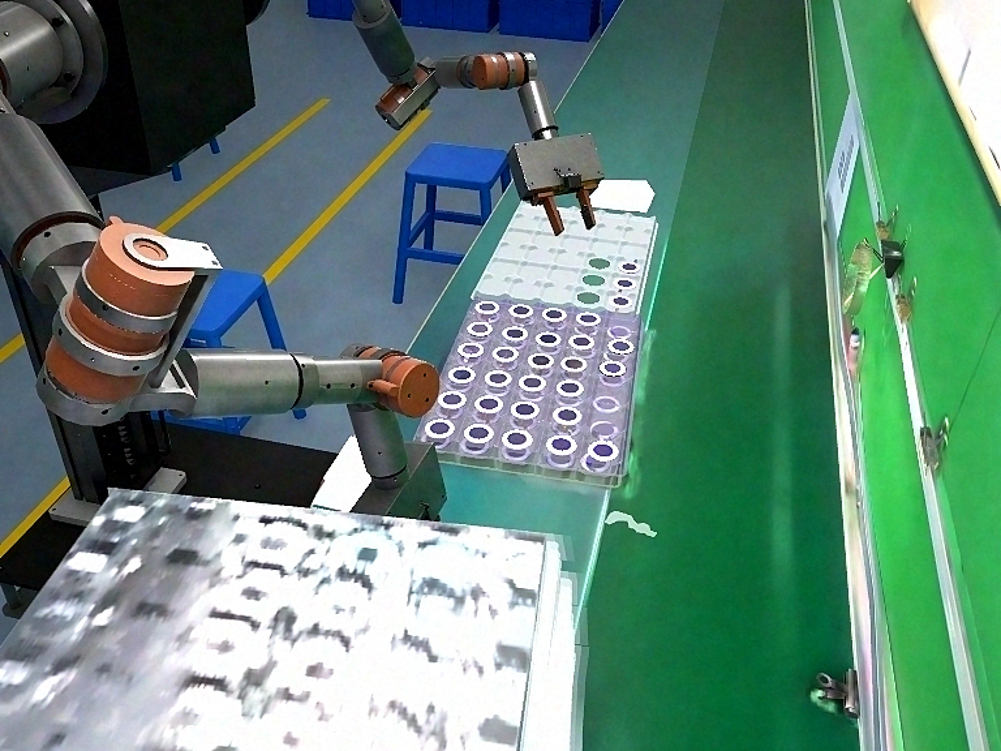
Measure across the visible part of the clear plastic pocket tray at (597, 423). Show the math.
Real size ≈ 30.4 cm
Edges: (442, 371), (636, 396)
Size in pixels = sqrt((636 - 442)^2 + (396 - 371)^2) = 196 px
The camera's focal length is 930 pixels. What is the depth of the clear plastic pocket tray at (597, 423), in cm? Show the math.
Distance from the camera = focal length * real size / size in pixels = 930 * 30.4 / 196 = 144.2 cm
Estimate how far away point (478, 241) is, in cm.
190.6
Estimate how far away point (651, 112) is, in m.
2.581
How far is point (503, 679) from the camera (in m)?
0.644
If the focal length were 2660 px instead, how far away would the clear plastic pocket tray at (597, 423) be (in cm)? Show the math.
Distance from the camera = focal length * real size / size in pixels = 2660 * 30.4 / 196 = 412.6 cm
